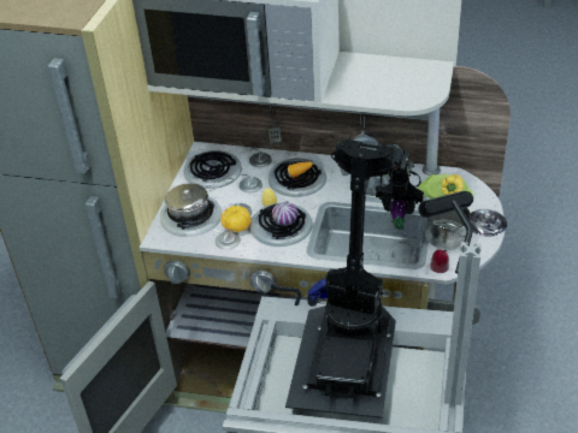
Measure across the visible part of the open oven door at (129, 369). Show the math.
True size ≈ 29.7 cm
Endpoints: (77, 427), (164, 332)
Size in pixels = √((164 − 77)² + (427 − 332)²) = 129 px
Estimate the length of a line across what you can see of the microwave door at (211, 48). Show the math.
True size ≈ 26.2 cm
Endpoints: (141, 48), (268, 48)
Size in pixels = 268 − 141 = 127 px
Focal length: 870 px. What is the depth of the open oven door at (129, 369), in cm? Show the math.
Depth = focal length × true size / size in pixels = 870 × 29.7 / 129 = 200.3 cm
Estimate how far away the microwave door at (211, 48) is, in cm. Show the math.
Depth = focal length × true size / size in pixels = 870 × 26.2 / 127 = 179.5 cm
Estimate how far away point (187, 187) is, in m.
1.912
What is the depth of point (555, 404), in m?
2.230
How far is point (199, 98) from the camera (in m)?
2.049
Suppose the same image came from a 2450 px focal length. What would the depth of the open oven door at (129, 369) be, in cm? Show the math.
Depth = focal length × true size / size in pixels = 2450 × 29.7 / 129 = 564.1 cm
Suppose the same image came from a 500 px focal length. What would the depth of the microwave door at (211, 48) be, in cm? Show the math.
Depth = focal length × true size / size in pixels = 500 × 26.2 / 127 = 103.1 cm
